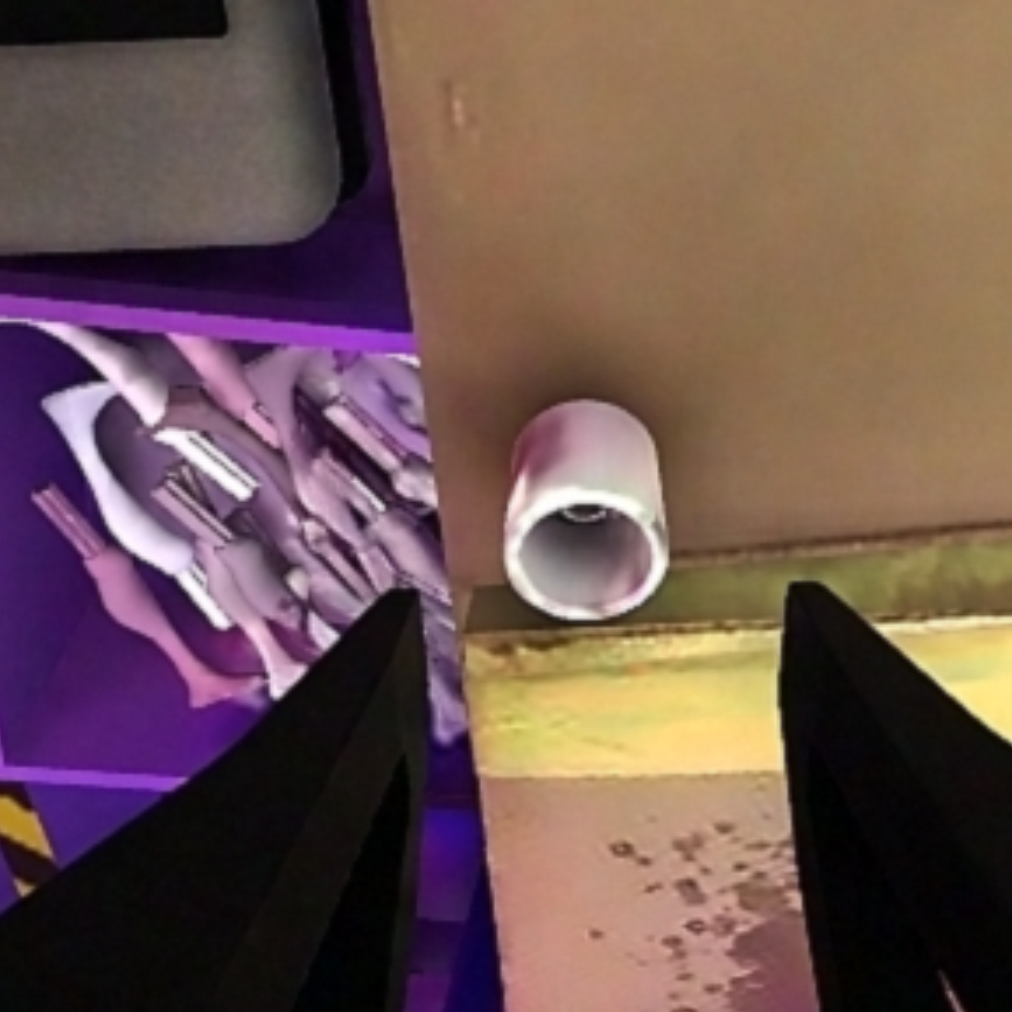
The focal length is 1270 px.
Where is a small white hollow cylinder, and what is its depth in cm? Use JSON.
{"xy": [569, 460], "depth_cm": 12.7}
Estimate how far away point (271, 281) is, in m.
0.85
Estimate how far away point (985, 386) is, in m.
0.14
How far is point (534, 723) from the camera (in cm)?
15.3
